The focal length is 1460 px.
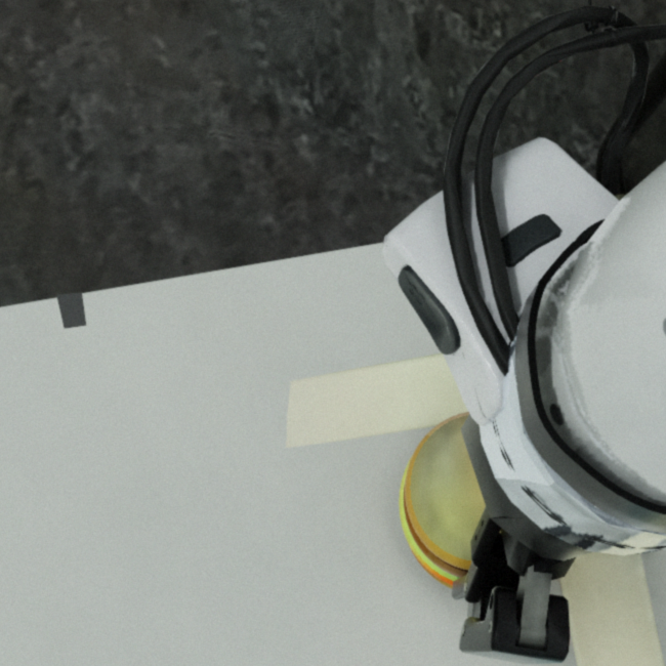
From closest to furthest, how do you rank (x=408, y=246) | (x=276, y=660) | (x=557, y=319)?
(x=557, y=319), (x=408, y=246), (x=276, y=660)

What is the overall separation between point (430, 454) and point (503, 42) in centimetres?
107.4

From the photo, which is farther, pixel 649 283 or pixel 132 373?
pixel 132 373

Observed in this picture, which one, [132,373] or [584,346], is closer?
[584,346]

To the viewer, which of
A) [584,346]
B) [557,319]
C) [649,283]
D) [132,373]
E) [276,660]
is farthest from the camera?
[132,373]

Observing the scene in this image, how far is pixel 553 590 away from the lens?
634 mm

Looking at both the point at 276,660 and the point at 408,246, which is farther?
the point at 276,660

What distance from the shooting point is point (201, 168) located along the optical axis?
5.159ft

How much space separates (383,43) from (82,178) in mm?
360

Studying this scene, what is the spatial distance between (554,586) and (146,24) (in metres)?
1.137

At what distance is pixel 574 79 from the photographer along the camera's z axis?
5.148ft

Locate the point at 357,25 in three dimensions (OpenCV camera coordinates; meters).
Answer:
(0.027, -0.339, 1.609)

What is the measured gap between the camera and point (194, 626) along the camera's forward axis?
0.642 m

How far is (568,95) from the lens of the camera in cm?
156.4

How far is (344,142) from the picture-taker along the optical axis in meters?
1.568

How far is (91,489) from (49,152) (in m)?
0.987

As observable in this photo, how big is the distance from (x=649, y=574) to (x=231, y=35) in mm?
1106

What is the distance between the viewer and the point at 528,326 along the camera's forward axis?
38.1cm

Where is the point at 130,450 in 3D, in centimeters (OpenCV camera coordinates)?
(-9.3, 5.4, 66.8)

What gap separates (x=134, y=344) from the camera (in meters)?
0.683

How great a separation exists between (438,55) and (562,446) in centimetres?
126.0

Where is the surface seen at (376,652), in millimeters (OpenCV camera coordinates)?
(19, 139, 632)

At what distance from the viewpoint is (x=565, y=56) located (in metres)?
0.458
